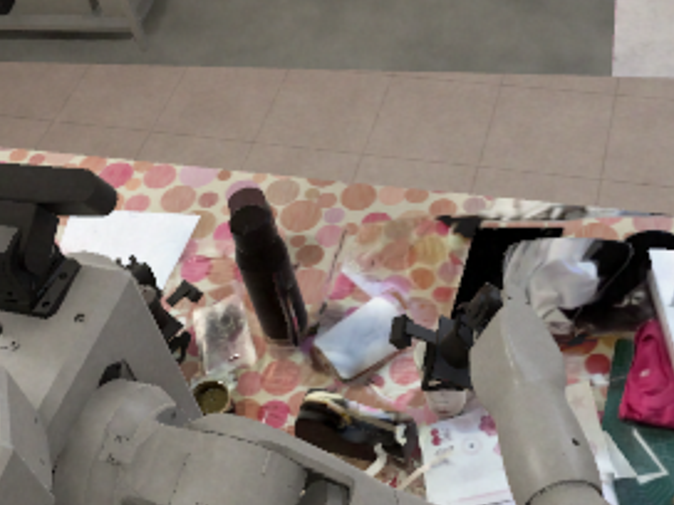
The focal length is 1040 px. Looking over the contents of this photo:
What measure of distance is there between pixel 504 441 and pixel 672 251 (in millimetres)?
809

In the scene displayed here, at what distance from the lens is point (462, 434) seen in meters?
1.782

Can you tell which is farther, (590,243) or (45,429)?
(590,243)

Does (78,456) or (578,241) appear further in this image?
(578,241)

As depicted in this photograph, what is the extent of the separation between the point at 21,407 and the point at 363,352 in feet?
3.724

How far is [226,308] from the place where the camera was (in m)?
2.036

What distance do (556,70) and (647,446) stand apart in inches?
77.84

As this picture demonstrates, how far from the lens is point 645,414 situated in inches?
68.63

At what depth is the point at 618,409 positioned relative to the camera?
5.831 feet

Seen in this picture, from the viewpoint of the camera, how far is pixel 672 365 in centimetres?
177.5

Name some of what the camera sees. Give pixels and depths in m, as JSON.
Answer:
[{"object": "black tape dispenser", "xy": [318, 414], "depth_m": 1.763}, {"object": "black vacuum flask", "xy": [266, 276], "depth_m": 1.803}]

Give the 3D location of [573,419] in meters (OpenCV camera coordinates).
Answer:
(0.281, 0.198, 1.227)

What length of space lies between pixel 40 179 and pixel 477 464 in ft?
3.452

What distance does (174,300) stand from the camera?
1.928 m

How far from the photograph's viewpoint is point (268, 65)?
3.704 metres

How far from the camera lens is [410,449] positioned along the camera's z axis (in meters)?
1.782

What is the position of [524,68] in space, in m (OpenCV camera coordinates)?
(0.639, -0.629, 3.484)
